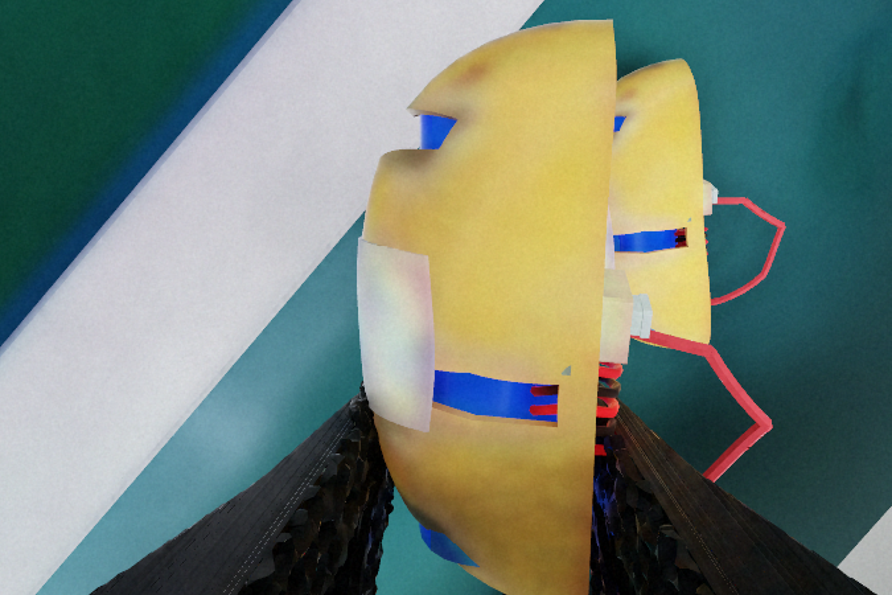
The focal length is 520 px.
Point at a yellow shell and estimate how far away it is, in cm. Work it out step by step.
Position in the image: (467, 376)
Opposite edges: (359, 333), (631, 315)
Apparent size = sqrt((631 - 359)^2 + (333 - 315)^2) = 273 px
Actual size ≈ 3.9 cm
Depth = focal length * actual size / apparent size = 520 * 3.9 / 273 = 7.4 cm
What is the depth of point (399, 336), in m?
0.07
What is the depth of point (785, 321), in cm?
20.4
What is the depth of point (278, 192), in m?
0.15
